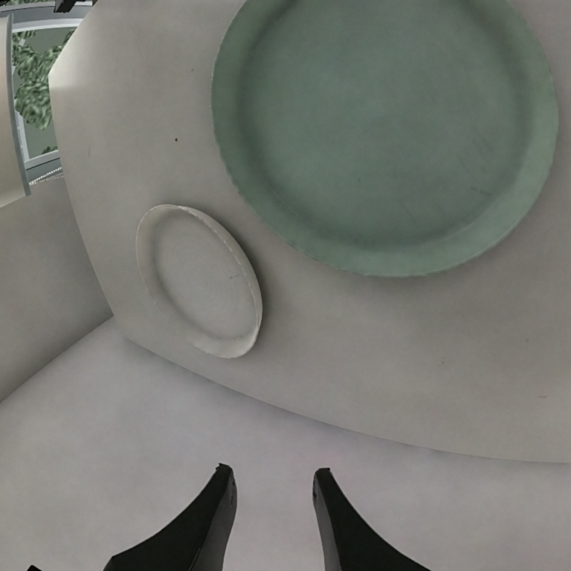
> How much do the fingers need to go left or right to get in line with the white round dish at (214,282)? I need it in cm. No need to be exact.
7 centimeters to the left, approximately.
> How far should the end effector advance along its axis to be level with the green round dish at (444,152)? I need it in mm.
Something like 33 millimeters.
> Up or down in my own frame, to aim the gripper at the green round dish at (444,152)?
It's up in the gripper's frame.
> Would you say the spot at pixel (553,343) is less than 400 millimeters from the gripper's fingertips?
Yes
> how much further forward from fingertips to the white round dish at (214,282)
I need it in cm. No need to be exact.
About 20 centimeters, forward only.
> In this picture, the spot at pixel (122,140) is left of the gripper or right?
For the spot at pixel (122,140), it's left.
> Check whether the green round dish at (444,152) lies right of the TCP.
Yes
